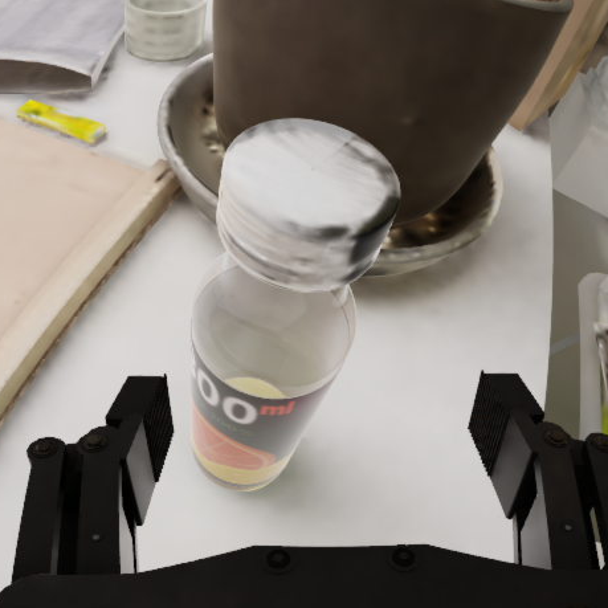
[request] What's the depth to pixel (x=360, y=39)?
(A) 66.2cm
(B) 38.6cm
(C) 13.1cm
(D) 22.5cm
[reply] (D) 22.5cm
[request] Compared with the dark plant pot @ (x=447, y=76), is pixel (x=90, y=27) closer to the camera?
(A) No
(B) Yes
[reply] (A) No
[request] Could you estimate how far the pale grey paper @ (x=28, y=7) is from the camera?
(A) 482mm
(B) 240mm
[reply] (A) 482mm
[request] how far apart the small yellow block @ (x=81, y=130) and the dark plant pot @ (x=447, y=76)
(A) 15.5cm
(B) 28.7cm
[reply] (B) 28.7cm
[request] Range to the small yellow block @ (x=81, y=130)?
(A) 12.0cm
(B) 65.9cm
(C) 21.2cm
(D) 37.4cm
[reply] (D) 37.4cm
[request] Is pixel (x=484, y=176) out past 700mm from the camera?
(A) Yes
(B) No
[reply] (B) No
